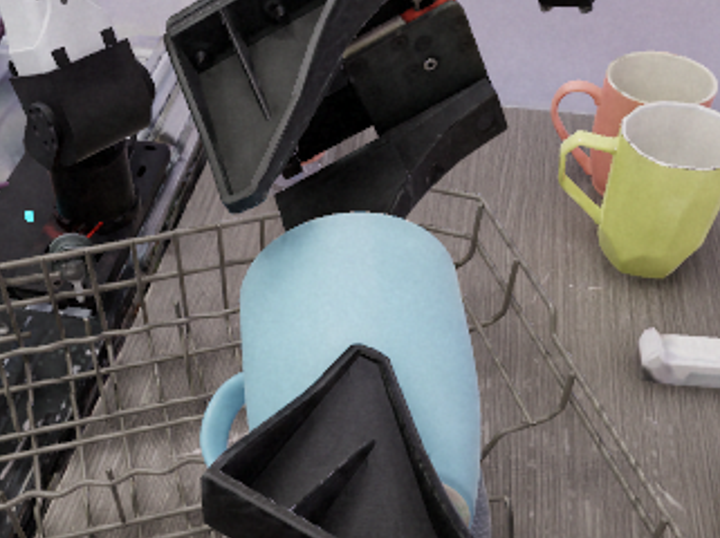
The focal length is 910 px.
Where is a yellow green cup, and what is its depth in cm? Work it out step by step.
Position in the image: (674, 153)
Edge pixels: (624, 116), (704, 240)
Apparent size = sqrt((704 - 624)^2 + (240 - 116)^2) = 148 px
Physical size: about 10.7 cm
Depth = focal length * physical size / apparent size = 910 * 10.7 / 148 = 65.8 cm
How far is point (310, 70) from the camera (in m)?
0.30
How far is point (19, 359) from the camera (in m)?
0.66
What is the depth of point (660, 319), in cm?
67.3
